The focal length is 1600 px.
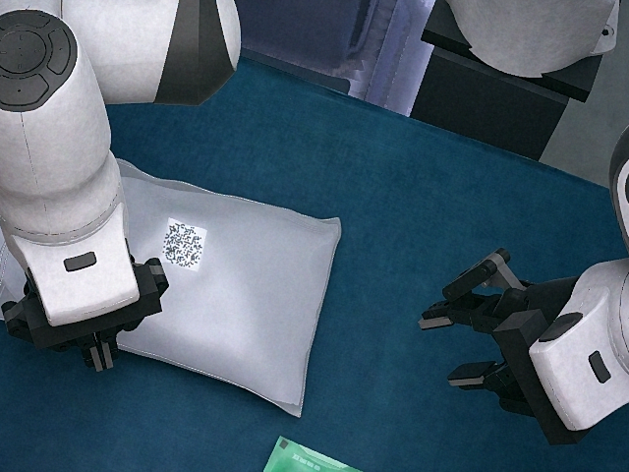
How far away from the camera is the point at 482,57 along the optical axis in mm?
1533

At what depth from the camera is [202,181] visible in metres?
1.450

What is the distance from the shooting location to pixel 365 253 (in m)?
1.439

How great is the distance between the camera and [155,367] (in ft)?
4.470

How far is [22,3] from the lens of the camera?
103.0 centimetres

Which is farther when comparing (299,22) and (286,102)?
(299,22)

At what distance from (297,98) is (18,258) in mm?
477

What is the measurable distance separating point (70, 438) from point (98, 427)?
25mm

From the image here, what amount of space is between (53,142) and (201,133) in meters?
0.483

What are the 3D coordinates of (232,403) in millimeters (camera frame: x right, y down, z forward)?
(-70, 142, 1357)

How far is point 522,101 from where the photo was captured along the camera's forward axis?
61.55 inches

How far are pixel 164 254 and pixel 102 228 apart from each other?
0.857ft

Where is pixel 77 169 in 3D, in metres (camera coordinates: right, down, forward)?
(-0.152, -0.042, 1.021)

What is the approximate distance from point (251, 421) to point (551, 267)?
316 millimetres

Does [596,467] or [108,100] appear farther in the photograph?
[596,467]

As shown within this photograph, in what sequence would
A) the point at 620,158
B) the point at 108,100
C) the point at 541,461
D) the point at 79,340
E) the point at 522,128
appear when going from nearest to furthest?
the point at 620,158
the point at 108,100
the point at 79,340
the point at 541,461
the point at 522,128

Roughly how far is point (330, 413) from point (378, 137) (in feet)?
0.922

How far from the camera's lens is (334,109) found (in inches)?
59.19

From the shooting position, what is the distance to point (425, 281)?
143.4 cm

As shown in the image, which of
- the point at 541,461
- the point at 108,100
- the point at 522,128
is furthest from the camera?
the point at 522,128

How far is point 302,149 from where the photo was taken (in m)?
1.479

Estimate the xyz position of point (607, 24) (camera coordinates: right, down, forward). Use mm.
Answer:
(287, -207, 1564)
